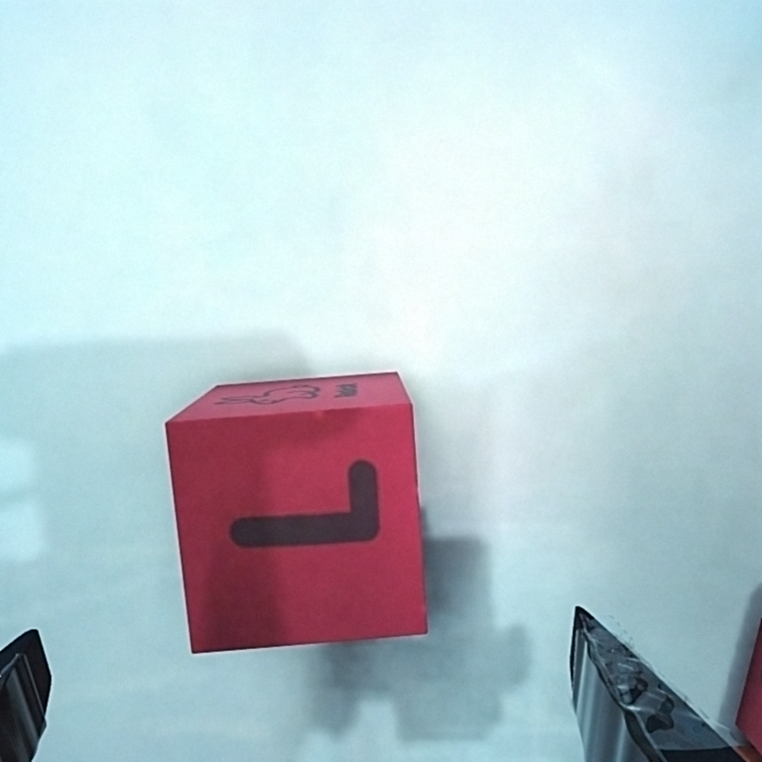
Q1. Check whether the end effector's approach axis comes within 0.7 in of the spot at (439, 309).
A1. No

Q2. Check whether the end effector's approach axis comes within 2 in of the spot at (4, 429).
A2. No

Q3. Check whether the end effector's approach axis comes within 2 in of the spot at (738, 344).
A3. No

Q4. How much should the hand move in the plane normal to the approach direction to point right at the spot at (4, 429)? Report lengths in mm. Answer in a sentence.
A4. The alignment correction needed for the spot at (4, 429) in the gripper frame is 87 mm to the left and 11 mm down.

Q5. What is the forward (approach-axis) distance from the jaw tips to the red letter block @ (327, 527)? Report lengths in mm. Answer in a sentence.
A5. The fingertips would draw even with the red letter block @ (327, 527) after a forward move of 38 mm.

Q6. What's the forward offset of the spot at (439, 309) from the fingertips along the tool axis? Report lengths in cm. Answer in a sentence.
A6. In the pointing direction, the distance still to close between the jaws and the spot at (439, 309) is 9.8 cm.

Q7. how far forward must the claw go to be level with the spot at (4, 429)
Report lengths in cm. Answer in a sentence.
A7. Along where the gripper points, the separation between its tips and the spot at (4, 429) is 8.9 cm.

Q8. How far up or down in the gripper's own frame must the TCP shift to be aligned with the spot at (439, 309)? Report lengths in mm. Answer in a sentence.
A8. The up/down offset of the spot at (439, 309) from the tool axis, in the gripper's own frame, is 19 mm up.

